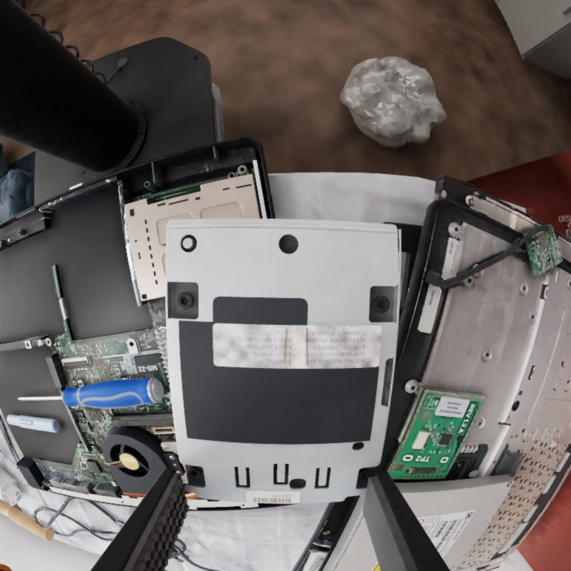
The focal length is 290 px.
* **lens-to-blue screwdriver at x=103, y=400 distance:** 17.0 cm
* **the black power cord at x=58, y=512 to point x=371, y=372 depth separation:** 10.7 cm
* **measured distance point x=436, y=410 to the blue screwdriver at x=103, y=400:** 21.9 cm
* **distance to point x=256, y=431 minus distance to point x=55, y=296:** -9.6 cm
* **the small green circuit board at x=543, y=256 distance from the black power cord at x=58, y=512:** 52.1 cm
